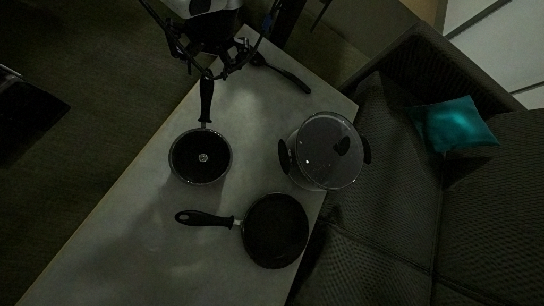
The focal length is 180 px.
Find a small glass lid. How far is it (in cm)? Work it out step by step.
Pixel: (205, 149)
Edge pixels: (200, 128), (200, 186)
Apparent size = 186 - 128 = 58 px
Real size ≈ 14.9 cm
Depth = focal length × real size / apparent size = 180 × 14.9 / 58 = 46.2 cm
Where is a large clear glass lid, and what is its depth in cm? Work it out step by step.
Pixel: (335, 158)
Edge pixels: (311, 115), (347, 186)
Apparent size = √((347 - 311)² + (186 - 115)²) = 80 px
Real size ≈ 22.9 cm
Depth = focal length × real size / apparent size = 180 × 22.9 / 80 = 51.5 cm
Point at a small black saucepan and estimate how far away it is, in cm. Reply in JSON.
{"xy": [206, 90], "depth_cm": 46.0}
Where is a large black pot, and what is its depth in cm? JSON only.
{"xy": [284, 155], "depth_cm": 48.2}
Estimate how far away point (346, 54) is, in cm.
144.1
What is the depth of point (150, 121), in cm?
90.5
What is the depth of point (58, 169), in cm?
76.0
